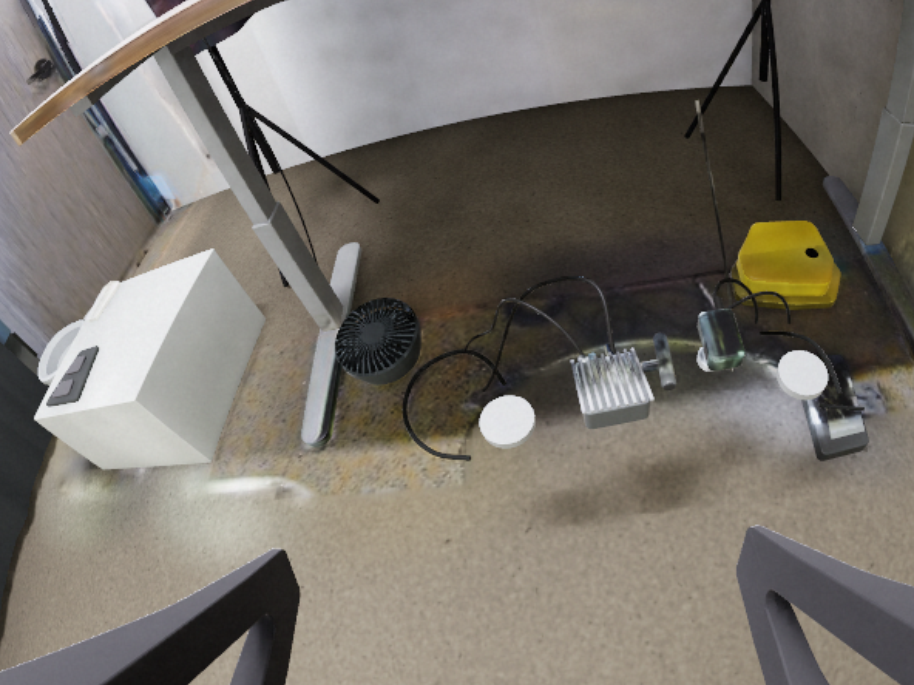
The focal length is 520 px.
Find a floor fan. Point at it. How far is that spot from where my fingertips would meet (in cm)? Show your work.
Where the fingertips would meet: at (518, 572), depth ~ 10.1 cm
Floor fan: at (396, 349), depth ~ 113.5 cm
Forward = object depth - fingertip depth = 113.5 - 10.1 = 103.4 cm
Right of the fingertips ~ -22.9 cm
Down from the fingertips ~ -7.0 cm
Total distance = sqrt(forward**2 + right**2 + down**2) = sqrt(103.4**2 + (-22.9)**2 + (-7.0)**2) = 106.1 cm
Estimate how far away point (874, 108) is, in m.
0.94
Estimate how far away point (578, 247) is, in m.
1.28
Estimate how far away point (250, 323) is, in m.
1.33
